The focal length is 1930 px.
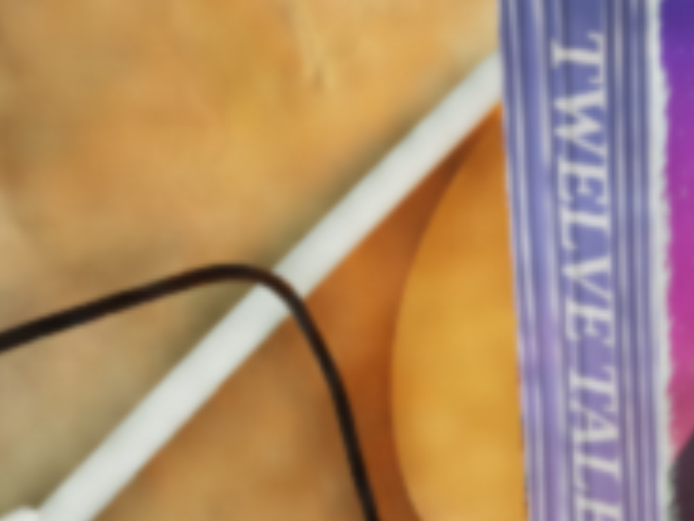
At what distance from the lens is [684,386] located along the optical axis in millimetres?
267

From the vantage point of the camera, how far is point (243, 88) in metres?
0.307

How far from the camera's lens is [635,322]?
0.264 meters

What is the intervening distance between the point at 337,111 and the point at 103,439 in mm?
64

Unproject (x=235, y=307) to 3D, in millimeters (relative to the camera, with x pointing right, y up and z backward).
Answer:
(-18, -8, -313)

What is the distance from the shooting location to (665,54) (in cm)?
25.1

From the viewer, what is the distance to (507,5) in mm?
262

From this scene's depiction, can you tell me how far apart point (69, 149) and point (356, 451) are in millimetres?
74

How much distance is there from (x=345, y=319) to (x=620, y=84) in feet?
0.291

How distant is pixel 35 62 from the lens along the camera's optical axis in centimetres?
28.8

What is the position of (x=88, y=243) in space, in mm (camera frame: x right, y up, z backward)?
(-39, 3, -299)

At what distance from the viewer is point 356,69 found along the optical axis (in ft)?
1.043

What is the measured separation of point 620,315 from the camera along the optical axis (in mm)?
266

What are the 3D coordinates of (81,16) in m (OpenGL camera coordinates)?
(-0.039, 0.036, -0.290)

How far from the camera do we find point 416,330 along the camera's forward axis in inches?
12.95
